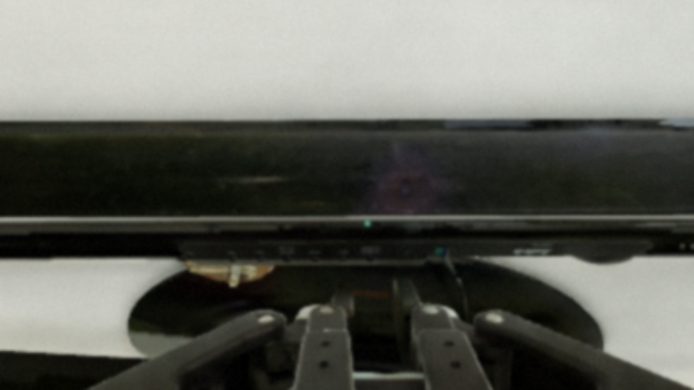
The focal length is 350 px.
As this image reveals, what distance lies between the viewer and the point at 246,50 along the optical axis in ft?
0.670

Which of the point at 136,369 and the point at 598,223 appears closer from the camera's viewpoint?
the point at 136,369

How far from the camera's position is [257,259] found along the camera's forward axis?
16.5cm

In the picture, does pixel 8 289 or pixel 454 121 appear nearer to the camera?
pixel 454 121

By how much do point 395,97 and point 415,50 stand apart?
2.6 cm

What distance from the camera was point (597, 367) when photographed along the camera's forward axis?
0.074 m

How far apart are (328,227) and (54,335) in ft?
1.008

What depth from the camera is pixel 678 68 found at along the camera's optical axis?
7.81 inches

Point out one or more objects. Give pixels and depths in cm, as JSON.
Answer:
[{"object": "black soundbar", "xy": [410, 168], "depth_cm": 16.6}]

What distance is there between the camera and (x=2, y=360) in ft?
0.829

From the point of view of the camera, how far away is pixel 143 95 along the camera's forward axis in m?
0.217

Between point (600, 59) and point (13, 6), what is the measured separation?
315mm

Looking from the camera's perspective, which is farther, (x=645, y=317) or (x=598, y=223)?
(x=645, y=317)

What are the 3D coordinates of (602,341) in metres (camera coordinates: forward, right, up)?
(0.280, 0.218, -0.125)

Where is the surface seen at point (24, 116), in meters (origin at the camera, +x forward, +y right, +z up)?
(0.225, -0.192, 0.044)

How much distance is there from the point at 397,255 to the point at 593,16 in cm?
16.4

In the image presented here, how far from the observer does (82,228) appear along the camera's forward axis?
160 millimetres

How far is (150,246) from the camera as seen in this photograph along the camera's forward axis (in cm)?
16.5
